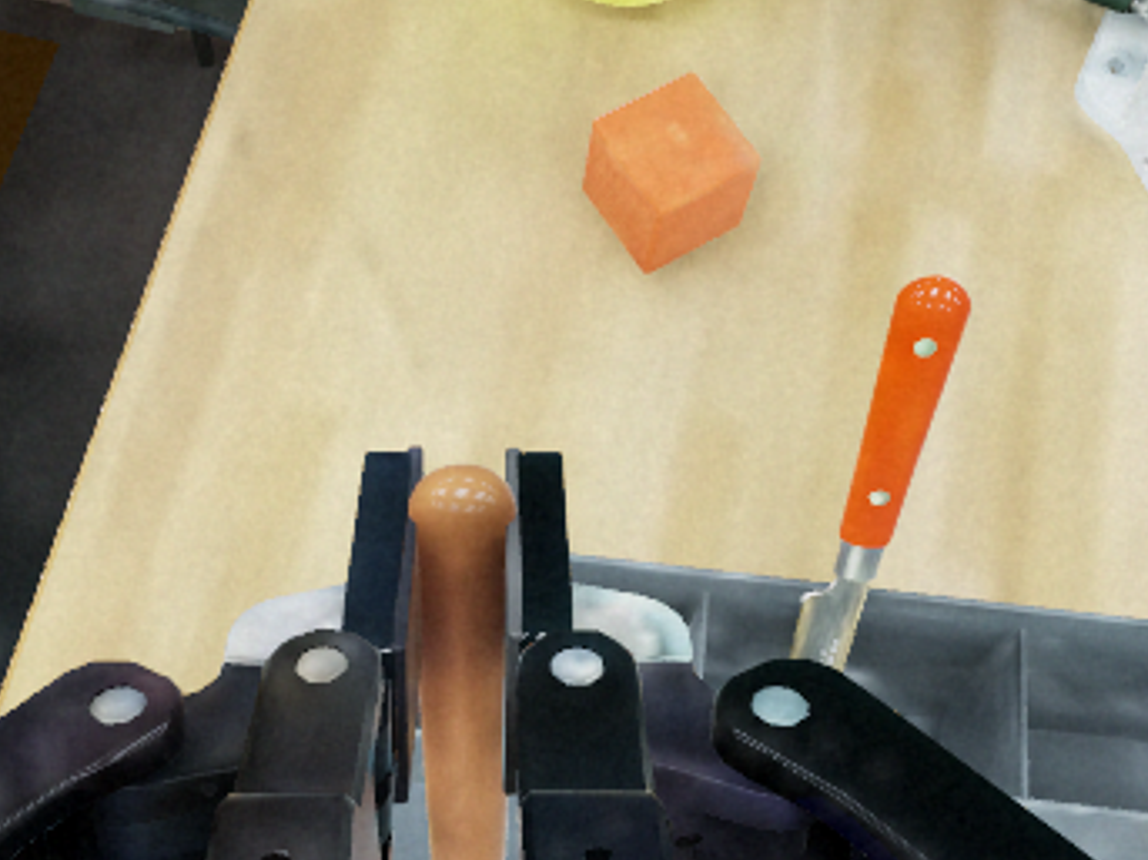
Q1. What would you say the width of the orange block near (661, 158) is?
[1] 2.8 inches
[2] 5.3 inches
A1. 1

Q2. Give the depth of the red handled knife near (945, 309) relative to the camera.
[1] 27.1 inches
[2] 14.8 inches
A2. 2

